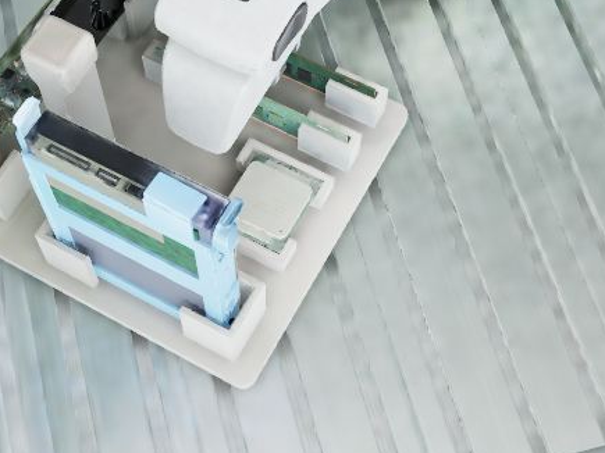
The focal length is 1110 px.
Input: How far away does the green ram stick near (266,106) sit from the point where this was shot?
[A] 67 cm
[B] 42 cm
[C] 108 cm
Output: [A]
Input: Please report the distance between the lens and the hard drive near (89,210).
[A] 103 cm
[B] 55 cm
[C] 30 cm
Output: [B]
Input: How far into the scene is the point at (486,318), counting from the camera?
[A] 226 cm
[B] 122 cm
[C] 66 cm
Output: [C]
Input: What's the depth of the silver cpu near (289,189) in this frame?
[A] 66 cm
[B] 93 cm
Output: [A]
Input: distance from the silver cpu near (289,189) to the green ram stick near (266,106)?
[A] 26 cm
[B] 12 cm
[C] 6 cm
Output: [C]
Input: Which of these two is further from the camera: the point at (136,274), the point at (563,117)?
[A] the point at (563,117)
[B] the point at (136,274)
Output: [A]
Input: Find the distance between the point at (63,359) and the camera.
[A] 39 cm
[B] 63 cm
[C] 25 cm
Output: [B]
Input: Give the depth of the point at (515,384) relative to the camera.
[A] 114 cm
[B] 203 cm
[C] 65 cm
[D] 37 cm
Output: [C]
